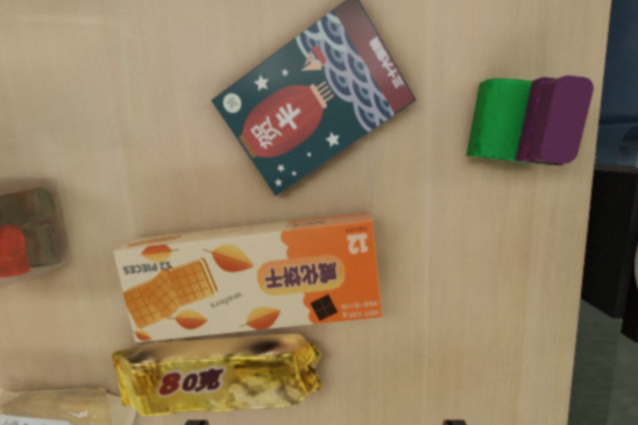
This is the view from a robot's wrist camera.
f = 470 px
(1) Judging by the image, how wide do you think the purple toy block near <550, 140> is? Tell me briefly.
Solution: I'd put it at 47mm.
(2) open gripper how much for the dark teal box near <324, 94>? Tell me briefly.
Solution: Close to 96mm.
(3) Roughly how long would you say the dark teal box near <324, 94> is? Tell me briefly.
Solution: I'd guess 146mm.
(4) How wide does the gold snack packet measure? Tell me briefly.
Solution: 70mm wide.
